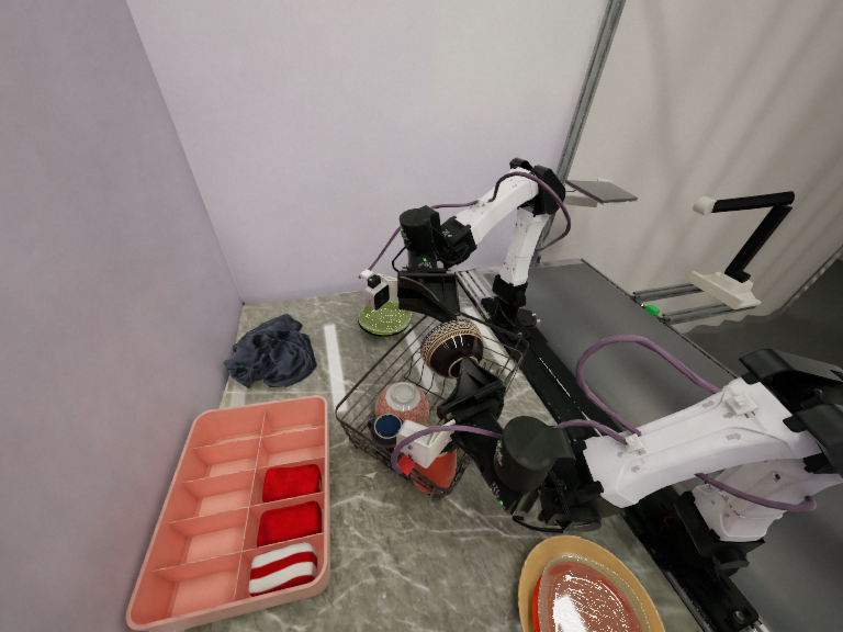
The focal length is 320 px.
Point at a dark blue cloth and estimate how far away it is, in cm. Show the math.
Pixel: (258, 349)
Edge pixels: (229, 372), (310, 340)
Size in the image = √((310 − 229)² + (372 − 340)²) = 87 px
Physical size ≈ 20.9 cm
Depth = focal length × physical size ÷ size in the image = 320 × 20.9 ÷ 87 = 76.9 cm
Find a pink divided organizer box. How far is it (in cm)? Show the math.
Pixel: (188, 532)
Edge pixels: (226, 407), (228, 617)
Size in the image = √((228 − 226)² + (617 − 407)²) = 210 px
Physical size ≈ 31.6 cm
Depth = focal length × physical size ÷ size in the image = 320 × 31.6 ÷ 210 = 48.2 cm
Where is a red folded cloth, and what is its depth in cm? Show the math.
Pixel: (306, 516)
Edge pixels: (284, 507), (291, 539)
Size in the image = √((291 − 284)² + (539 − 507)²) = 33 px
Physical size ≈ 4.8 cm
Depth = focal length × physical size ÷ size in the image = 320 × 4.8 ÷ 33 = 46.5 cm
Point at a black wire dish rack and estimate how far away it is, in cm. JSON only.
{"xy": [431, 483], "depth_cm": 49.6}
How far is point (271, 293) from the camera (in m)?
1.032
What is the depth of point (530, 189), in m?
0.672
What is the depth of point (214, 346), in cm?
73.3
